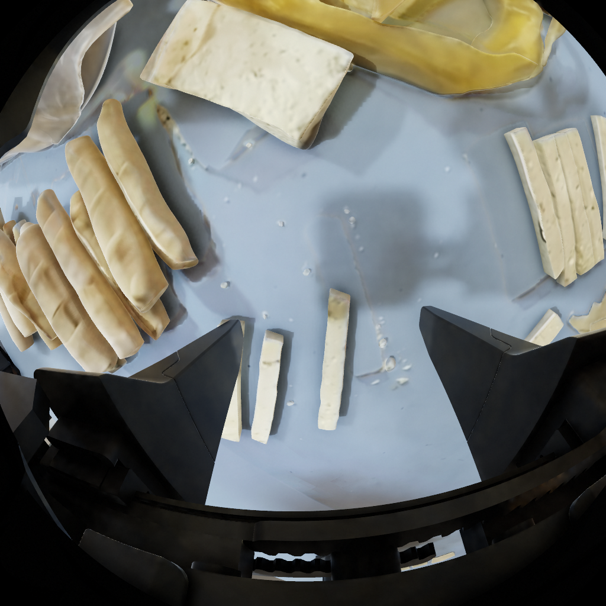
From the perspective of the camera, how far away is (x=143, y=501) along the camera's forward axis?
0.040 meters

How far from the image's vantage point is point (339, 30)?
8.0cm

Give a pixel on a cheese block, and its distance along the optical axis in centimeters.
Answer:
[289, 96], 9.5 centimeters

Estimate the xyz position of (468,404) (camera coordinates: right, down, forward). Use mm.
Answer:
(54, 33, 74)

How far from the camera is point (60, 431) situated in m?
0.042

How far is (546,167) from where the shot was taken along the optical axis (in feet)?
0.360

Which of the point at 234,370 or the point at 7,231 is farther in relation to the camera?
the point at 7,231

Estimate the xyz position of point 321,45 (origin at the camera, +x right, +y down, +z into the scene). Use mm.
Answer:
(8, -112, 83)

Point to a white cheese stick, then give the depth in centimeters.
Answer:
[334,338], 15.6 centimeters

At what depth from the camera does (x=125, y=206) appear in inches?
4.72

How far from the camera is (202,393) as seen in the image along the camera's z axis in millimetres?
75

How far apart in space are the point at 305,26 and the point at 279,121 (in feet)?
0.177

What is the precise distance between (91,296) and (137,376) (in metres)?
0.103

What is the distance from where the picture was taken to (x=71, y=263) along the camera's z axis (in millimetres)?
120

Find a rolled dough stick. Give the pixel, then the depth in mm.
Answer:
(81, 152), 104 mm

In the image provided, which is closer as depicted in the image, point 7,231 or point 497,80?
point 497,80

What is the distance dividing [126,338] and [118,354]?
17mm

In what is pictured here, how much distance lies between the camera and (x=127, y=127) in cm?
11.1

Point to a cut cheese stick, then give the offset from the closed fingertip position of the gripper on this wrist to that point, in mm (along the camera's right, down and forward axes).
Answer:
(548, 221), offset (143, -61, 7)

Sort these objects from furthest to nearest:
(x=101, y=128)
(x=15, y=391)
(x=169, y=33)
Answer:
(x=101, y=128)
(x=169, y=33)
(x=15, y=391)

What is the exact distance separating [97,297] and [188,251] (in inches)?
2.46
